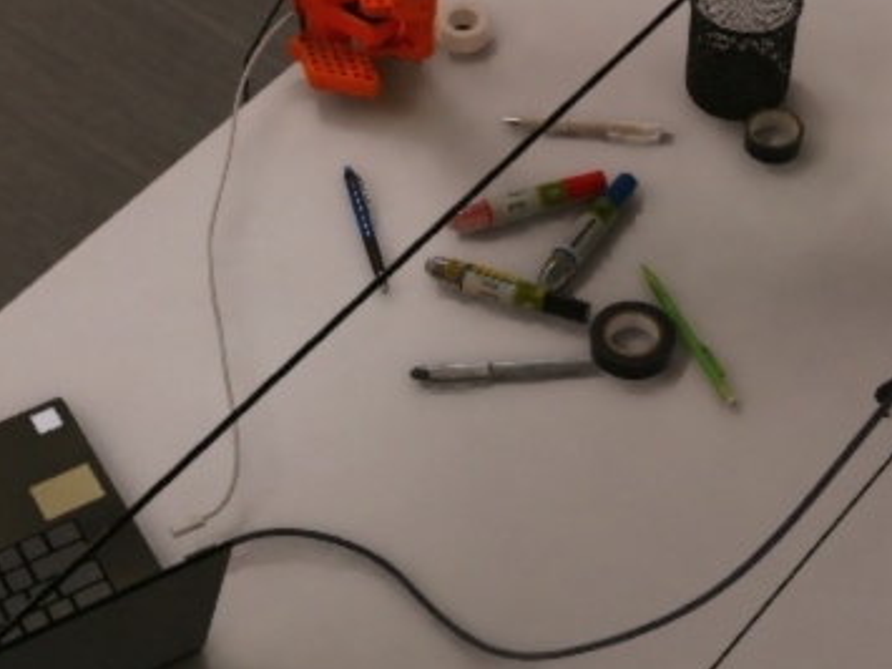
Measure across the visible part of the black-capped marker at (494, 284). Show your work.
Actual size ≈ 9.7 cm
Edges: (425, 265), (544, 299)
Apparent size = √((544 - 425)² + (299 - 265)²) = 124 px
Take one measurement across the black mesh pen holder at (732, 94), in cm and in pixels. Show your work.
Actual size ≈ 8.3 cm
Edges: (688, 36), (793, 41)
Apparent size = √((793 - 688)² + (41 - 36)²) = 105 px
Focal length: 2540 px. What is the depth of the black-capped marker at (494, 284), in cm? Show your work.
Depth = focal length · actual size / apparent size = 2540 · 9.7 / 124 = 198.7 cm
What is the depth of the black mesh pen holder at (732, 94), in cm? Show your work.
Depth = focal length · actual size / apparent size = 2540 · 8.3 / 105 = 200.8 cm
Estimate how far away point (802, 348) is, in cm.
190.5
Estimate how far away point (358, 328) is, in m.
1.924
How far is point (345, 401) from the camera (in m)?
1.877
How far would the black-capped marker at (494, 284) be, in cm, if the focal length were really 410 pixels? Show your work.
Depth = focal length · actual size / apparent size = 410 · 9.7 / 124 = 32.1 cm
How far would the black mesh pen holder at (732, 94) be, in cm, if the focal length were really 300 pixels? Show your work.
Depth = focal length · actual size / apparent size = 300 · 8.3 / 105 = 23.7 cm
